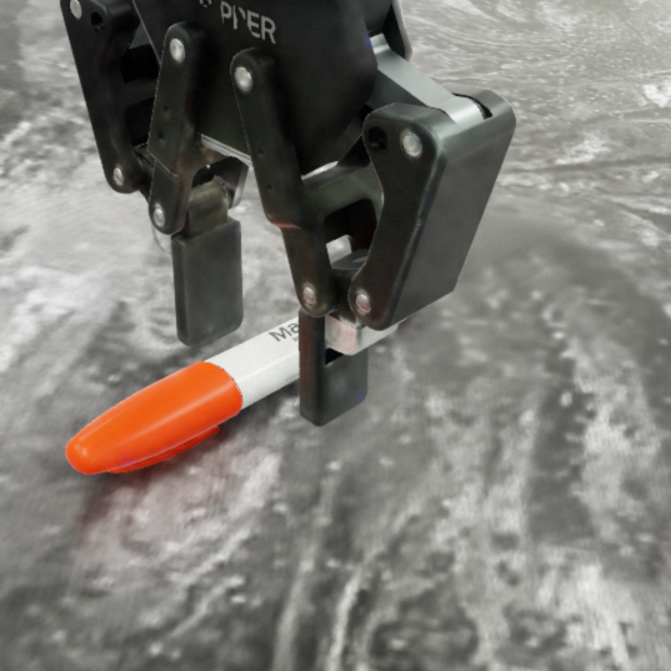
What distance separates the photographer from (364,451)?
0.343 meters

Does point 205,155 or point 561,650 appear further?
point 205,155

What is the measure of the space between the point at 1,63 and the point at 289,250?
339mm

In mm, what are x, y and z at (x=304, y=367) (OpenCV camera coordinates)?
(-8, 9, 321)

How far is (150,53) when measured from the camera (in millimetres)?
345

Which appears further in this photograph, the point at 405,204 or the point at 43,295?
the point at 43,295

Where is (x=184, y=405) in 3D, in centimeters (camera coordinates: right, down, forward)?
(-4.2, 1.9, 33.1)

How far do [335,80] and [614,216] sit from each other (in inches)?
8.87

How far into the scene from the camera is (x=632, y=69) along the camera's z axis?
598 mm

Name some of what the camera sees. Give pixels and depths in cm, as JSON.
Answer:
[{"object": "red capped marker pen", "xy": [278, 352], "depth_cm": 35.6}]

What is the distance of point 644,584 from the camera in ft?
0.989

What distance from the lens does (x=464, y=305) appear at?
41.0cm

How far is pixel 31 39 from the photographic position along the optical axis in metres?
0.612

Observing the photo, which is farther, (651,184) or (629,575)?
(651,184)

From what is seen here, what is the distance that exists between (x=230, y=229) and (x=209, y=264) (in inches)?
0.47

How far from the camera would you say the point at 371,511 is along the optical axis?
322mm

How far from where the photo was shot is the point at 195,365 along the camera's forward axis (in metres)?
0.347

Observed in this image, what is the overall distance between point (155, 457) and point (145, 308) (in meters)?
0.083
